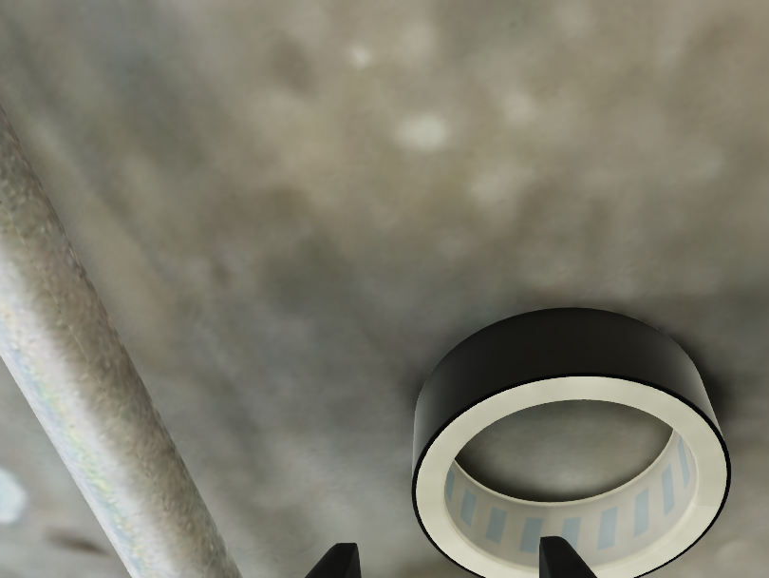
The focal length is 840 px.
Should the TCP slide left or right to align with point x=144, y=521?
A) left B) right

A)

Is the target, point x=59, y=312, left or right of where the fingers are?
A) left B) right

A)

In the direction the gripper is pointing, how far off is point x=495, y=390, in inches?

0.4 inches

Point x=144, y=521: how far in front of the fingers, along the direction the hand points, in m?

0.005 metres

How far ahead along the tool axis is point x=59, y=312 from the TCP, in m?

0.005 metres

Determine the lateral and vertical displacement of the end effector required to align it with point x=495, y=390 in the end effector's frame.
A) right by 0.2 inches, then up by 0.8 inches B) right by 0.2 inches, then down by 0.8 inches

A)

